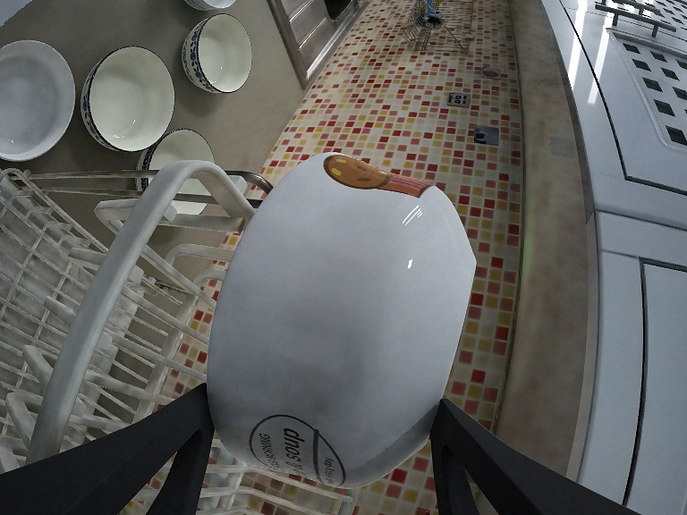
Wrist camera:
Judging by eye, the white bowl at (377, 251) is 8.8 centimetres from the camera.
The z-distance from the camera to pixel (35, 189) is 24.7 centimetres.
The z-distance from the camera to pixel (0, 350) is 28.1 centimetres.
